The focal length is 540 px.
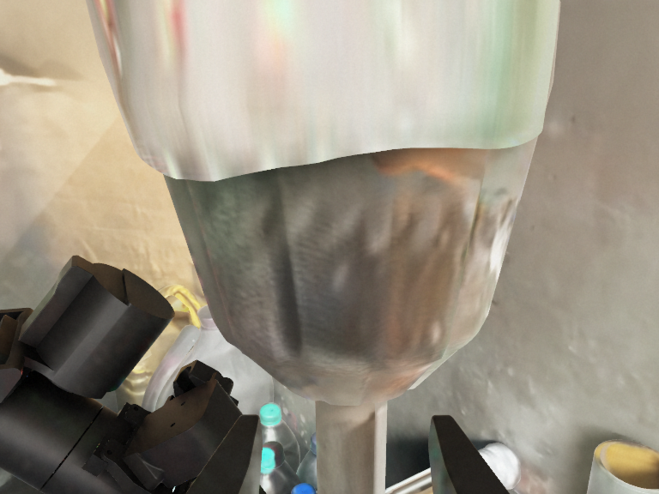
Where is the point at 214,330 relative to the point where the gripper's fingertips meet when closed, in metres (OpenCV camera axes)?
(-0.183, 0.090, 0.723)

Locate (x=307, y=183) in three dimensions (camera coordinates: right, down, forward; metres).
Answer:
(-0.002, -0.007, 0.060)

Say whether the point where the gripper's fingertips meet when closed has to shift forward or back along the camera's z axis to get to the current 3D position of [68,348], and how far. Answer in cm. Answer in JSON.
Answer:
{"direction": "forward", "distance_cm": 18.2}

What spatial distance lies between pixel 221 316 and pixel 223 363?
0.77 metres

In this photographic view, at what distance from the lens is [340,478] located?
101 millimetres

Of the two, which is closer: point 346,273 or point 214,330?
point 346,273

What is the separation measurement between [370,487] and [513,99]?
0.08m

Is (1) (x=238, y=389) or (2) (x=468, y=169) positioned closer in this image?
(2) (x=468, y=169)

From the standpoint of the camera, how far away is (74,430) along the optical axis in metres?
0.31

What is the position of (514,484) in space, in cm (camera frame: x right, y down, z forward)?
(16.9, 21.7, 49.2)

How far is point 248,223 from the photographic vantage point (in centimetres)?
6.6

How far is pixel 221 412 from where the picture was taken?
1.051 feet

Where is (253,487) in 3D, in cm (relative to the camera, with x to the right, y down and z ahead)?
(-1.5, 4.7, 10.6)

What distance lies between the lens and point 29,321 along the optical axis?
1.015 ft

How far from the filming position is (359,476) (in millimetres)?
101

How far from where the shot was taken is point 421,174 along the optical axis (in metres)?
0.06

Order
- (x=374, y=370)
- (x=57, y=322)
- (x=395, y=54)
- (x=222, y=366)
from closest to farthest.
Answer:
(x=395, y=54) → (x=374, y=370) → (x=57, y=322) → (x=222, y=366)

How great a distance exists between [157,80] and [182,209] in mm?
24

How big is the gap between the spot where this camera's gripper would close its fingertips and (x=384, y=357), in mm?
51

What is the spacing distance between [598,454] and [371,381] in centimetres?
38.2

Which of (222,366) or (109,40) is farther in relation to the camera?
(222,366)

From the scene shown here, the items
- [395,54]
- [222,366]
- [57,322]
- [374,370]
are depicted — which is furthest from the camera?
[222,366]

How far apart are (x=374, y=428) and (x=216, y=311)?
0.126 feet

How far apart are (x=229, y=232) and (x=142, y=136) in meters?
0.01

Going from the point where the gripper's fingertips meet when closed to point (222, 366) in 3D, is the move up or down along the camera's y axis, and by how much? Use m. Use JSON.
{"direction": "down", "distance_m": 0.141}

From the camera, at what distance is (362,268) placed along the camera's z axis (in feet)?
0.21

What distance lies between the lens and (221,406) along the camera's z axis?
324 mm
